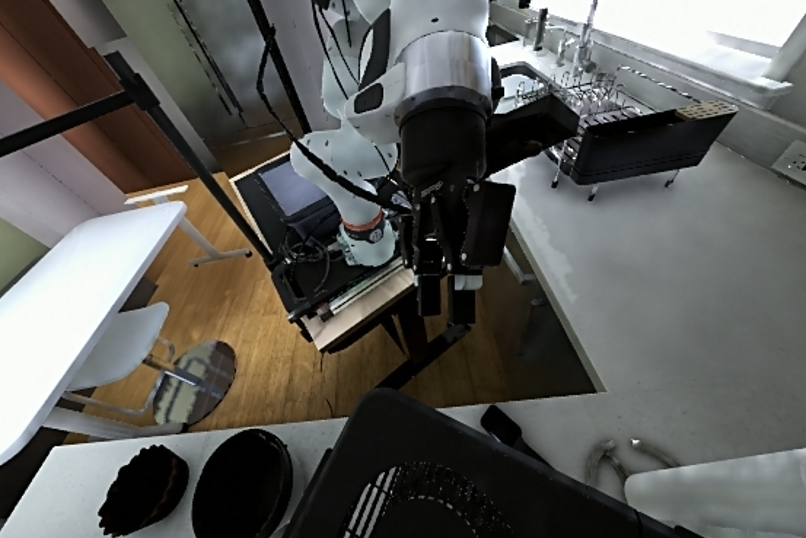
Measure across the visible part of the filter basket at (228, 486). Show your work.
True span ~ 15.0 cm
Opposite edges: (208, 460), (278, 529)
Span in pixels = sqrt((278 - 208)**2 + (529 - 460)**2) = 98 px
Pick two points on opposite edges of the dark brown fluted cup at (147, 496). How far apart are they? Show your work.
True span ~ 11.6 cm
Opposite edges: (115, 479), (171, 510)
Span in pixels = sqrt((171 - 115)**2 + (510 - 479)**2) = 64 px
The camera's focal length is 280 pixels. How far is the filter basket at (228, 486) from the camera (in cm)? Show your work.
Distance = focal length * true span / span in pixels = 280 * 15.0 / 98 = 42.9 cm
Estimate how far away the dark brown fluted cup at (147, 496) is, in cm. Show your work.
Distance = focal length * true span / span in pixels = 280 * 11.6 / 64 = 50.8 cm
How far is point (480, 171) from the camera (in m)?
0.234
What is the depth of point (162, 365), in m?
1.437
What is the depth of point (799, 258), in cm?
55.2
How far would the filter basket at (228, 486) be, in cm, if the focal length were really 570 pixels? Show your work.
Distance = focal length * true span / span in pixels = 570 * 15.0 / 98 = 87.2 cm
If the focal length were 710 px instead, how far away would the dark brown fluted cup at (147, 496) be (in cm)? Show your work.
Distance = focal length * true span / span in pixels = 710 * 11.6 / 64 = 128.7 cm
